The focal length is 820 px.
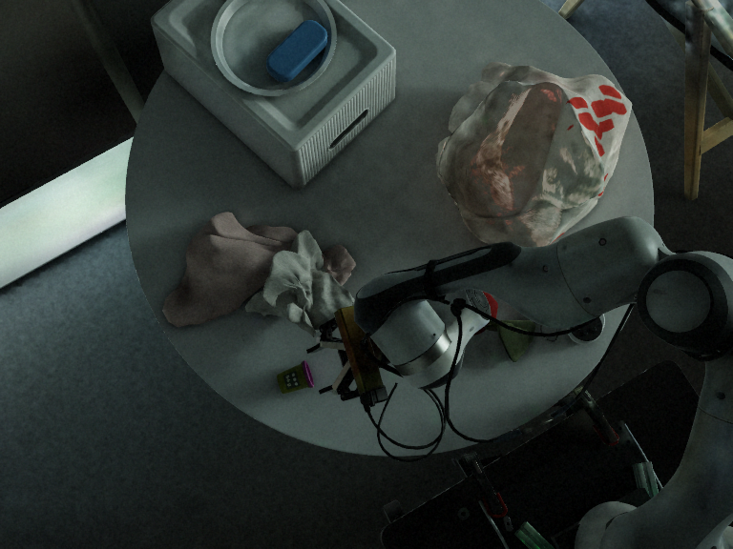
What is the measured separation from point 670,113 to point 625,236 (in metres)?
1.62

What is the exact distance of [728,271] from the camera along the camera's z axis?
919 millimetres

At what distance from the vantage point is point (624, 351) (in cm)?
225.4

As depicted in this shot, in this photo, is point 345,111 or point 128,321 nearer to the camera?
point 345,111

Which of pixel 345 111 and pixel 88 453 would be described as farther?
pixel 88 453

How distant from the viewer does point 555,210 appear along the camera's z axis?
1471 mm

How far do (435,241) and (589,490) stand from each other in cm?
51.6

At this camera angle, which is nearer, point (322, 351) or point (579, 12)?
point (322, 351)

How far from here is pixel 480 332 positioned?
1.48m

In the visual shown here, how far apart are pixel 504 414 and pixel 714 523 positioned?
569 mm

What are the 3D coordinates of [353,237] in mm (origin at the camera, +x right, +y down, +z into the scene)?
(-24, -69, 1537)

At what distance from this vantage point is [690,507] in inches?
36.75

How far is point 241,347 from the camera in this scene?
147.8 cm

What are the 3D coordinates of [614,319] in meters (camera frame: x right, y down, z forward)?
(0.458, 0.084, 1.519)

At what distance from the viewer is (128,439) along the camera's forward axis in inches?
84.86

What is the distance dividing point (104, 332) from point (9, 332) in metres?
0.26

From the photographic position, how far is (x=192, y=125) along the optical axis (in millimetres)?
1578
